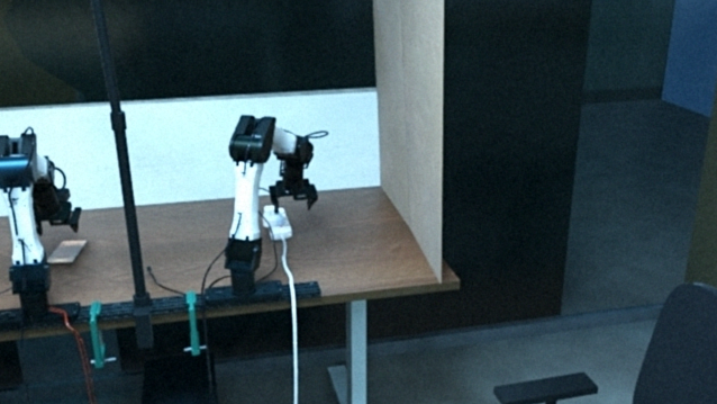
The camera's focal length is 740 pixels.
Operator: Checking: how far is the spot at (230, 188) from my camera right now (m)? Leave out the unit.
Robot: 2.62
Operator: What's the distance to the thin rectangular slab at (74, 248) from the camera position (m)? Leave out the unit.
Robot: 2.21
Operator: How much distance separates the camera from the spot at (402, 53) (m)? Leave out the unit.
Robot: 2.16
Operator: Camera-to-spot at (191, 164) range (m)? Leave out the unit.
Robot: 2.56
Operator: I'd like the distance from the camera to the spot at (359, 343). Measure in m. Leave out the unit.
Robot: 2.46
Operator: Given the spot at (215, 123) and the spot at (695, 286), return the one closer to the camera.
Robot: spot at (695, 286)
